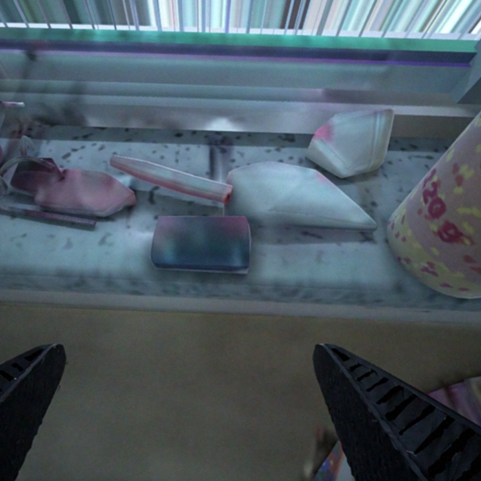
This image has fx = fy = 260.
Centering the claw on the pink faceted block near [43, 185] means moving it 4.0 inches left and 0.9 inches up.
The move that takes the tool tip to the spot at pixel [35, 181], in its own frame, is 4.2 inches left, 1.0 inches up and 4.1 inches forward.
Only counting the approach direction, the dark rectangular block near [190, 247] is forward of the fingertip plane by 2.5 inches.
